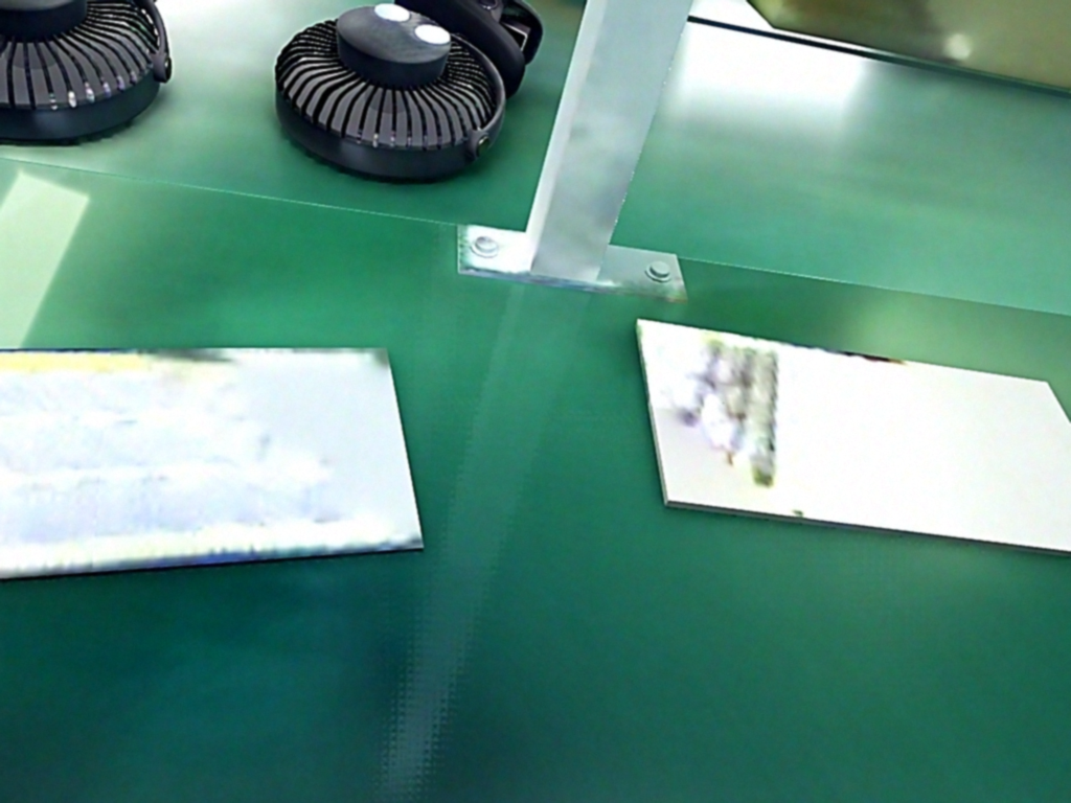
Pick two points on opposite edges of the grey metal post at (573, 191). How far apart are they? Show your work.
Real size ≈ 14.1 cm
Opposite edges: (572, 288), (577, 40)
Size in the image = √((577 − 572)² + (288 − 40)²) = 248 px
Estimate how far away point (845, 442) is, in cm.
51.2
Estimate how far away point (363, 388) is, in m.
0.462
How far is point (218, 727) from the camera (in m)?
0.337
